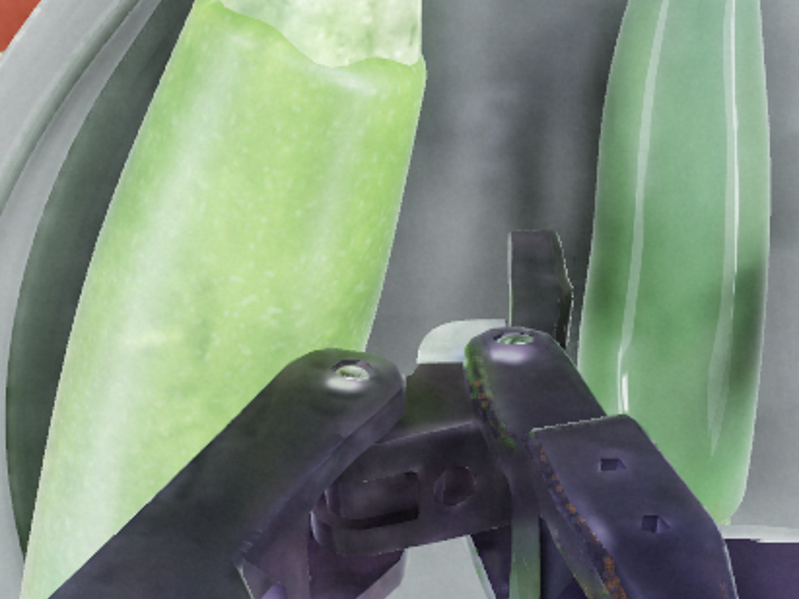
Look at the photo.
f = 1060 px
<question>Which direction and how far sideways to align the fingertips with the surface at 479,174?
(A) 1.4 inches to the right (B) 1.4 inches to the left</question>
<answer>B</answer>
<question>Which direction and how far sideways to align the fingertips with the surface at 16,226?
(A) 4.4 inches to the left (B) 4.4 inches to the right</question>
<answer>A</answer>
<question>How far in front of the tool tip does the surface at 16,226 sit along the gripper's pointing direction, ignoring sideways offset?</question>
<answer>0.4 inches</answer>
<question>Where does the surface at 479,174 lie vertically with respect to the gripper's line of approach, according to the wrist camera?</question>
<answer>0.4 inches up</answer>
